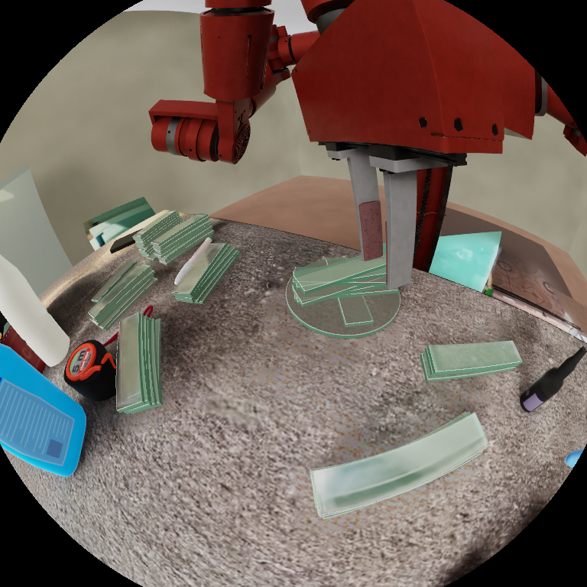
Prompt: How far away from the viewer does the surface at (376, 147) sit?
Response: 9.3 cm

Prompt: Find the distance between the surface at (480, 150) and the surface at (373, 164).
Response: 6.0 cm

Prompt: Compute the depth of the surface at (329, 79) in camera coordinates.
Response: 9.0 cm

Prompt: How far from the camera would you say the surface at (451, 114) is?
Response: 4.4 cm

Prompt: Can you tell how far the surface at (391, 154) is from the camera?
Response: 8.4 cm

